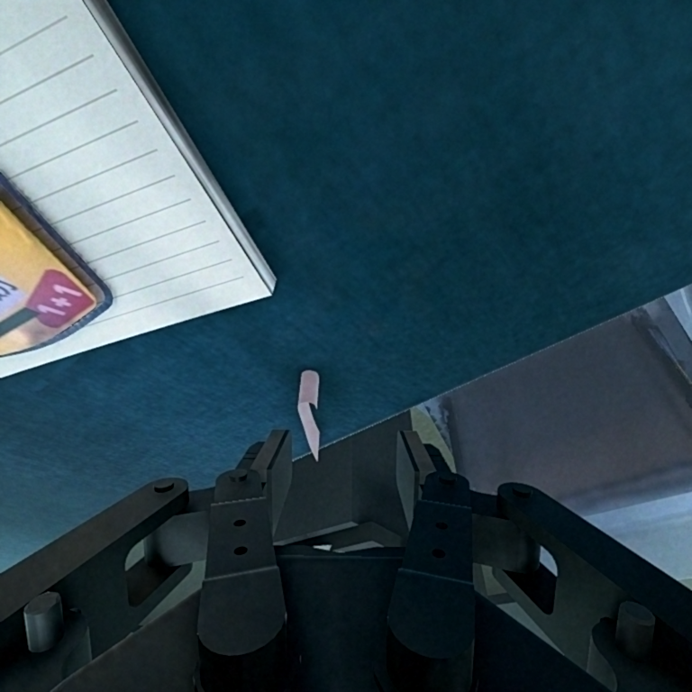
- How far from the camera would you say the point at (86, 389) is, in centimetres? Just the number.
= 22.2
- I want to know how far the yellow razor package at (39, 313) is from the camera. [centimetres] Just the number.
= 15.9
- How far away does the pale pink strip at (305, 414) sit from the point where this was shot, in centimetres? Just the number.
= 21.7
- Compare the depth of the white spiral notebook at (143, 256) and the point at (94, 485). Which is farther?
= point at (94, 485)
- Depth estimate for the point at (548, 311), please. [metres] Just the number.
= 0.177
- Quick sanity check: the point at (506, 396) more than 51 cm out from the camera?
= No.
